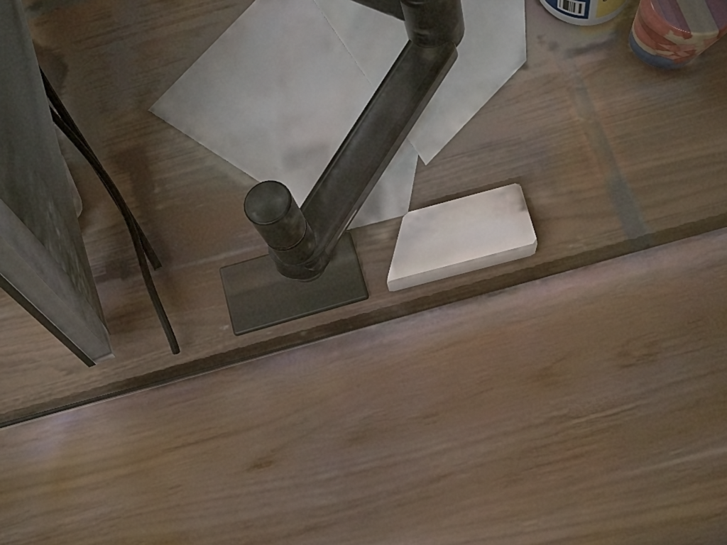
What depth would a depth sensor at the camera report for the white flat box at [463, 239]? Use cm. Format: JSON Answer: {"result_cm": 76.8}
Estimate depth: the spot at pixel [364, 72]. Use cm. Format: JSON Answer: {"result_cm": 86.5}
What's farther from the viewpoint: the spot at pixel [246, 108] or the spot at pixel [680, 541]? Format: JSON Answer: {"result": "spot at pixel [246, 108]"}
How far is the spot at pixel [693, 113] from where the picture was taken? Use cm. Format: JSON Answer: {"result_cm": 81.9}
